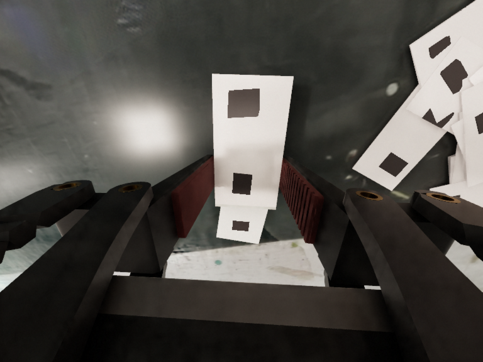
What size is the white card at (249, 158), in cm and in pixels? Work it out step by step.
Real size: about 8.8 cm
Edge pixels: (248, 205), (252, 75)
Size in the image = sqrt((252 - 248)^2 + (205 - 75)^2) = 130 px
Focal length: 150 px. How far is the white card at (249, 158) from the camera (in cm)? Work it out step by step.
Depth = focal length * real size / size in the image = 150 * 8.8 / 130 = 10.2 cm
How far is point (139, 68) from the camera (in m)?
0.12
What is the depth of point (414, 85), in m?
0.12
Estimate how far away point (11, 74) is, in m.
0.13
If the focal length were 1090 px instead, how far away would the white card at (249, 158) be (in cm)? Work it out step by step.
Depth = focal length * real size / size in the image = 1090 * 8.8 / 130 = 73.8 cm
